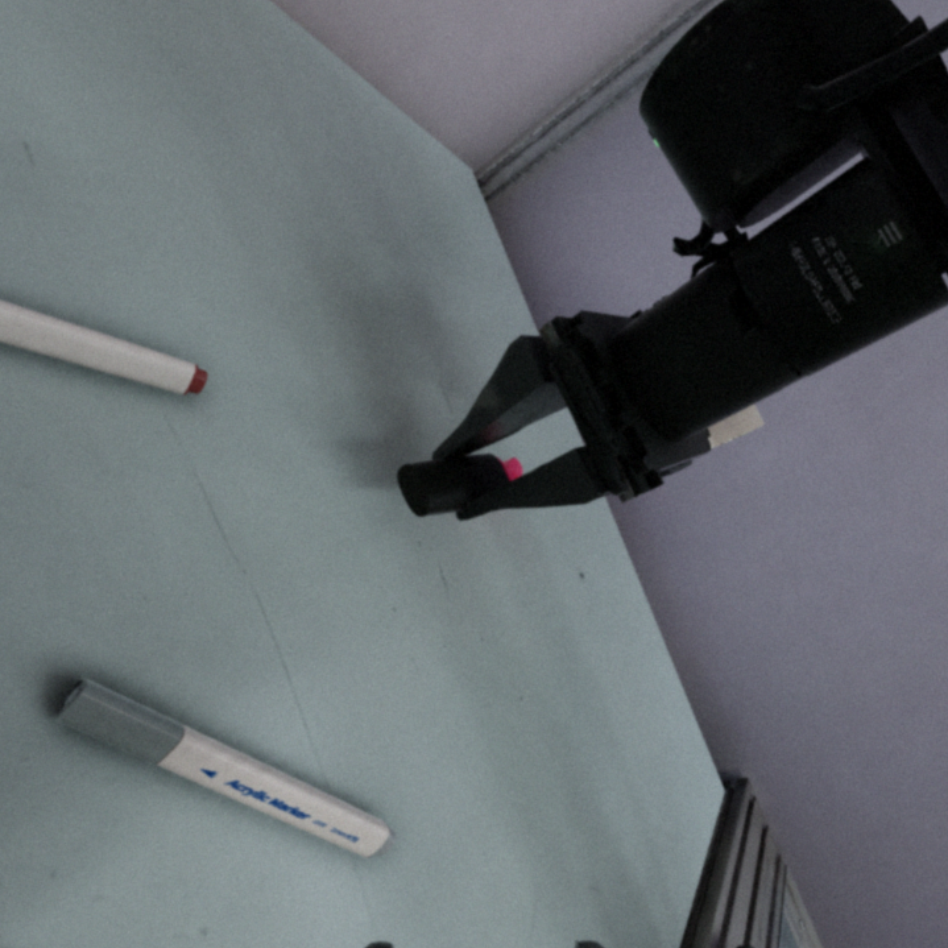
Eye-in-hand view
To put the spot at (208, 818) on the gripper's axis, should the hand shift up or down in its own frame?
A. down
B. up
A
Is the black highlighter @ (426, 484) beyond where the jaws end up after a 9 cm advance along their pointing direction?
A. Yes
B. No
A
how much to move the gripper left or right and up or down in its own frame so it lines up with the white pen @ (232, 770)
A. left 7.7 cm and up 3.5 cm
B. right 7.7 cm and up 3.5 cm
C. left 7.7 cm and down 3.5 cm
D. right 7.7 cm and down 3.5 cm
C
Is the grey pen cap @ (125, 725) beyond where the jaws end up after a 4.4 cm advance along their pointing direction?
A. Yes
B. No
A
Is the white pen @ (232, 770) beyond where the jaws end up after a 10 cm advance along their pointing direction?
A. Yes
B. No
B
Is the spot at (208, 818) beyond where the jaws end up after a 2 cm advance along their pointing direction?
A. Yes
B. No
A
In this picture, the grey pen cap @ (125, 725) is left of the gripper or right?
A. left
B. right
A
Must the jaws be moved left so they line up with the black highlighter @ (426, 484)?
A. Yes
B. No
A
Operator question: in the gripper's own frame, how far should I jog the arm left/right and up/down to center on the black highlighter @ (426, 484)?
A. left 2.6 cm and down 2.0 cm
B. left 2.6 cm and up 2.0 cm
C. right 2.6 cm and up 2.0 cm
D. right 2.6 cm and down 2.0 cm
B
